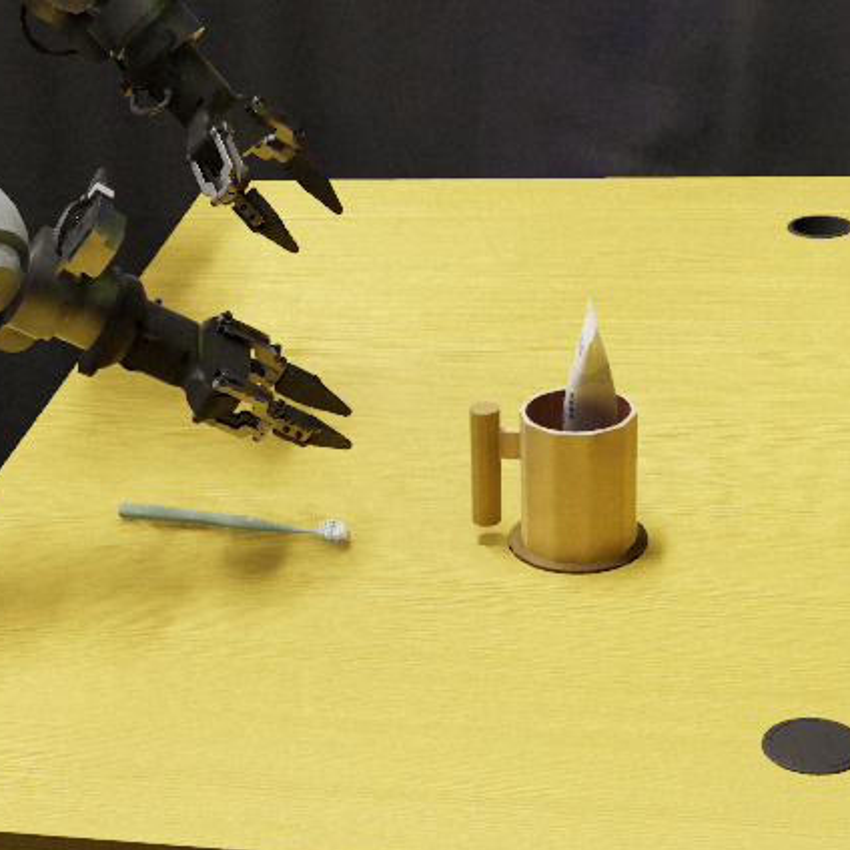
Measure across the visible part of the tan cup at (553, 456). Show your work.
Actual size ≈ 12.6 cm
Opposite edges: (553, 388), (553, 560)
Size in pixels = 560 - 388 = 172 px
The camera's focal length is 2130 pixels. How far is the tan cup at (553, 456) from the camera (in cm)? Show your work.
Distance = focal length × actual size / size in pixels = 2130 × 12.6 / 172 = 156.0 cm
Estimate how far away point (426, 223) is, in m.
2.175
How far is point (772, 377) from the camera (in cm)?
177.6
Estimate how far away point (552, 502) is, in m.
1.511
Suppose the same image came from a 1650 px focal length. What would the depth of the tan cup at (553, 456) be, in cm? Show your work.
Distance = focal length × actual size / size in pixels = 1650 × 12.6 / 172 = 120.9 cm
